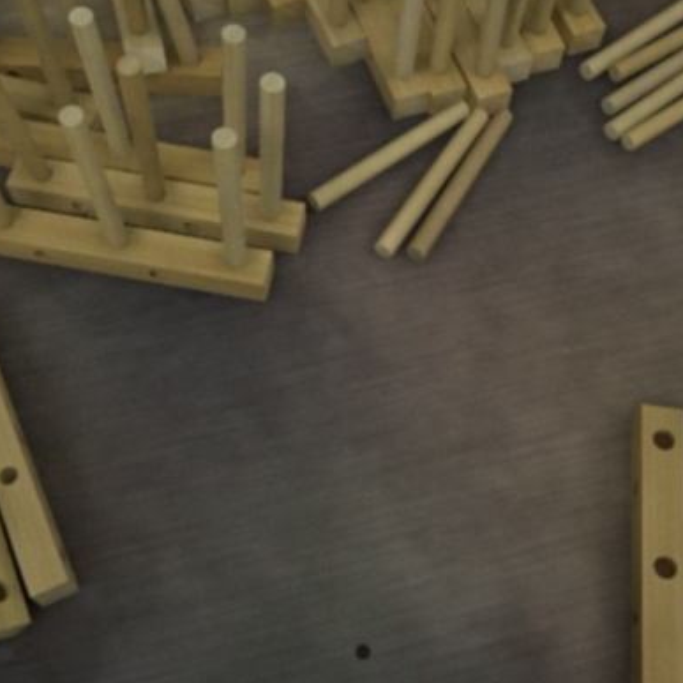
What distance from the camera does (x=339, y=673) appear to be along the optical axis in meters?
0.354

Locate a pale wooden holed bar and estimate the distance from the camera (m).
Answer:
[667, 507], 0.370 m

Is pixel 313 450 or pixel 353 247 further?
pixel 353 247

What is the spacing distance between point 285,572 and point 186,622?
0.139ft

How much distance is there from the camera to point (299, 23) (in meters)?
0.499

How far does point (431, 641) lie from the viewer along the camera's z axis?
1.179 feet

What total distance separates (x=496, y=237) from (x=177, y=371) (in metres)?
0.160

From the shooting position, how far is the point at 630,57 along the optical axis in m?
0.480

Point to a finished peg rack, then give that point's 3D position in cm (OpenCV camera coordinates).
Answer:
[175, 212], at (-7.5, -5.8, 42.7)

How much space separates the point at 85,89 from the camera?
1.563 ft

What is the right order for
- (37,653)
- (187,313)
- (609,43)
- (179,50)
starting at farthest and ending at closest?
(609,43)
(179,50)
(187,313)
(37,653)

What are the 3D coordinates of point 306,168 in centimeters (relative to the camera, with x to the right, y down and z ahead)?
(-1.7, -8.3, 45.8)

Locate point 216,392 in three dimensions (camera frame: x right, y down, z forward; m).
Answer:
(-0.054, 0.022, 0.404)

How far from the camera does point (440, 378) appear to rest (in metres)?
0.409

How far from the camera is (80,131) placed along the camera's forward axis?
0.345 m

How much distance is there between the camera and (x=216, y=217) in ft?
1.398

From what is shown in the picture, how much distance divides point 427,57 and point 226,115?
125 mm

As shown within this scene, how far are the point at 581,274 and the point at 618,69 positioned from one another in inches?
4.61

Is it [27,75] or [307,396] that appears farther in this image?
[27,75]
